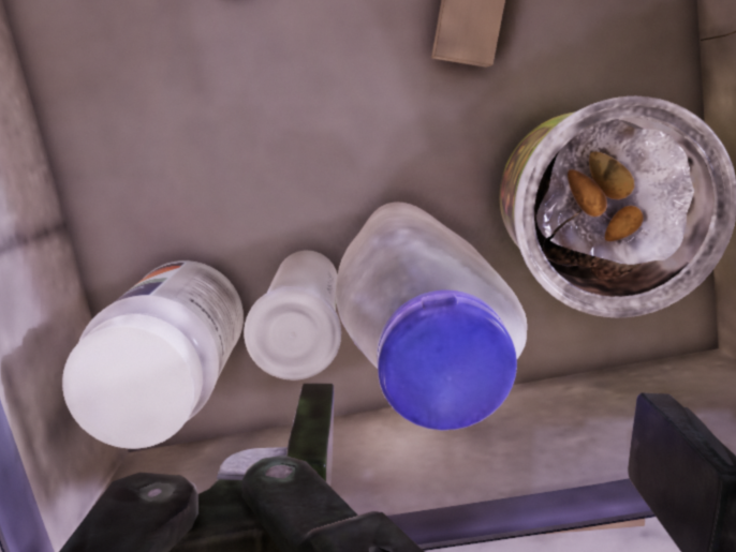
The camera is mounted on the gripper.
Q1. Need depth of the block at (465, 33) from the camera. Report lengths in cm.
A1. 30.0

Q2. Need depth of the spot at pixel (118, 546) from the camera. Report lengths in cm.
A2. 9.4

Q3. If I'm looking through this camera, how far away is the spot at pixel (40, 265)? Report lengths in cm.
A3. 29.9

